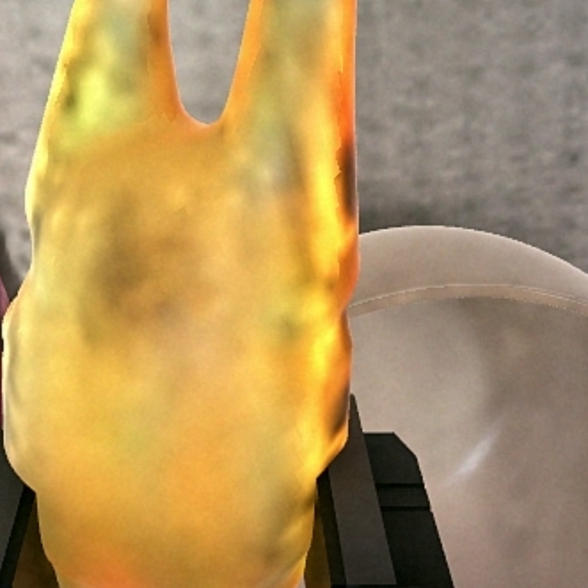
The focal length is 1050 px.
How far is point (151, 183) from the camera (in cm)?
10.9
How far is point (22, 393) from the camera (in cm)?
11.5
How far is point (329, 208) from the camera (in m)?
0.109
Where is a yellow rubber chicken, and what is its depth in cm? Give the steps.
Pixel: (230, 295)
Opposite edges: (32, 248), (358, 248)
Span in pixels = 358 - 32 = 326 px
Real span ~ 3.6 cm
Distance from the camera = focal length * real span / span in pixels = 1050 * 3.6 / 326 = 11.6 cm
